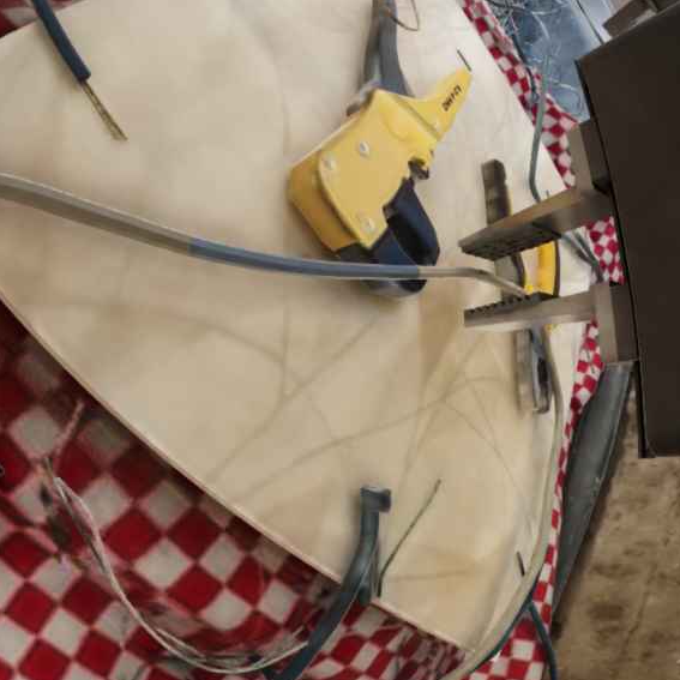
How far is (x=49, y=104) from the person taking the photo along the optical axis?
0.344 feet

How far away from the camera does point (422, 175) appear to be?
0.633 ft

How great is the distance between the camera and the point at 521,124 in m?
0.32

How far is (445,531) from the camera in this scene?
190 mm

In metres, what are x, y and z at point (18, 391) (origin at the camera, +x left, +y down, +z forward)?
(0.090, 0.016, 0.114)

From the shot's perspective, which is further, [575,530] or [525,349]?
[575,530]

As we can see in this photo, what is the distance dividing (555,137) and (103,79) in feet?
1.32

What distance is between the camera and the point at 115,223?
3.87 inches

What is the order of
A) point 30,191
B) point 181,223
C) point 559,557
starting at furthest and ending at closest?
point 559,557, point 181,223, point 30,191

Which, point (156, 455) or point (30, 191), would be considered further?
point (156, 455)

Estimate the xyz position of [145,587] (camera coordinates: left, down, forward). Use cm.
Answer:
(6.4, 8.1, 13.4)

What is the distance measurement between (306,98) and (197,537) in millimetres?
164

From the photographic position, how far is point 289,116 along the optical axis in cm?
16.4

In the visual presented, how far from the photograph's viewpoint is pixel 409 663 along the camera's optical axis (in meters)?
0.19

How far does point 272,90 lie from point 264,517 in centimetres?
14.7

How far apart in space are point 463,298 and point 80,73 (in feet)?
0.61

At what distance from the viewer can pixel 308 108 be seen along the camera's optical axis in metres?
0.17
